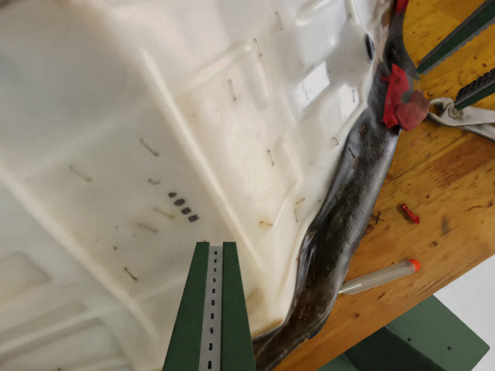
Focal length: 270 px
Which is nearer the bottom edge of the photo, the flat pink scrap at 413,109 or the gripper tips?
the gripper tips
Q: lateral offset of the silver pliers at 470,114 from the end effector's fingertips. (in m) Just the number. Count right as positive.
+0.247
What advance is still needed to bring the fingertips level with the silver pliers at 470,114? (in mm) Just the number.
200
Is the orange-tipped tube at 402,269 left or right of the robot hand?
right
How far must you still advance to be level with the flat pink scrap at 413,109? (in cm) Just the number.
15.8
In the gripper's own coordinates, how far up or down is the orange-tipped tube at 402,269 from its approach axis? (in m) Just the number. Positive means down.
+0.112
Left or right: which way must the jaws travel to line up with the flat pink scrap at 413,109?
right
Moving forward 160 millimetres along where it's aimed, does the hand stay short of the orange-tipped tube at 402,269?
no
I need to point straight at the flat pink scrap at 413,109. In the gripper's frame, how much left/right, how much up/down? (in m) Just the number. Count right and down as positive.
+0.160, -0.029
